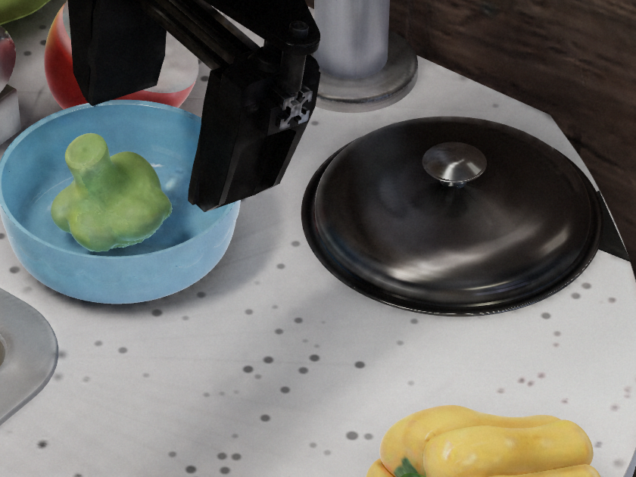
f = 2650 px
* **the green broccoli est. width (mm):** 30
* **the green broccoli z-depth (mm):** 812
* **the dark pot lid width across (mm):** 95
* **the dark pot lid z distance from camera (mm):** 825
